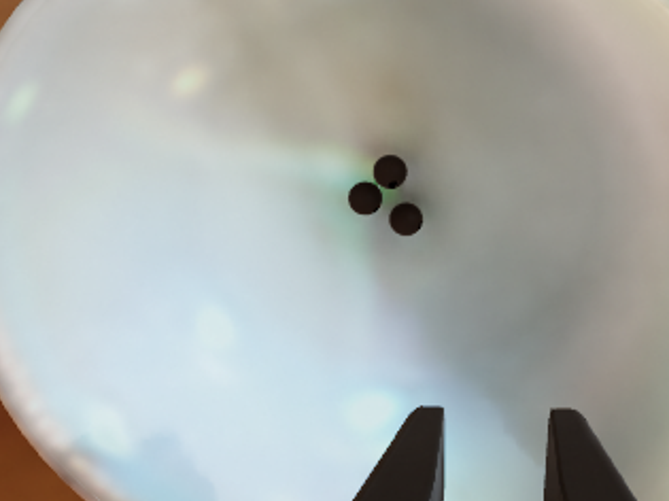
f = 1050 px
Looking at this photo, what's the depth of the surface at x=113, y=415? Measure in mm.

174

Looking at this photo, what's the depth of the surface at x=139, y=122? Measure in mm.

169

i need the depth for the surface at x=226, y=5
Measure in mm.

159

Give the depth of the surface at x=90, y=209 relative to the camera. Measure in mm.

171

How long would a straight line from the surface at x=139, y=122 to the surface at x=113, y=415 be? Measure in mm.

46

